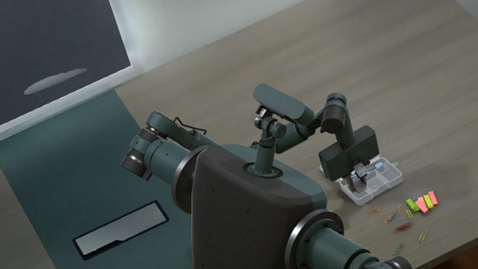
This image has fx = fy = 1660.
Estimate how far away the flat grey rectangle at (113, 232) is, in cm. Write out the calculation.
True span ≈ 23.6 cm
Opposite edges: (80, 248), (160, 211)
Span in pixels = sqrt((160 - 80)^2 + (248 - 211)^2) = 88 px
Distance from the camera = focal length * true span / span in pixels = 1660 * 23.6 / 88 = 445.2 cm
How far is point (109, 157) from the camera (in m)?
4.702
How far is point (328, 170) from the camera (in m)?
4.207
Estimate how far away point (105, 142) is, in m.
4.757
